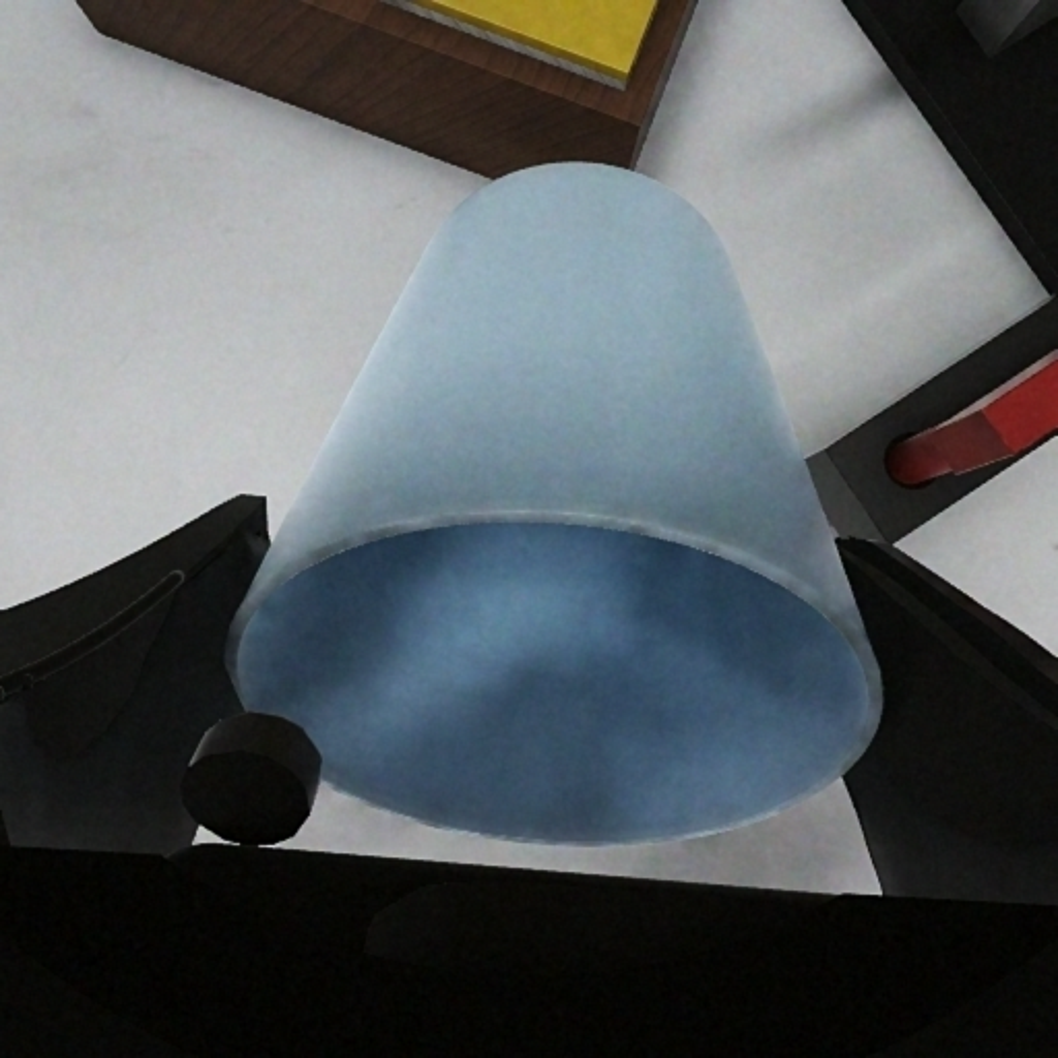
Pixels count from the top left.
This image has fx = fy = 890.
[INFO] the light blue cup width, estimated (inches): 2.7
[INFO] the light blue cup depth (inches): 6.1
[INFO] the red bar distance from lens (inches): 6.1
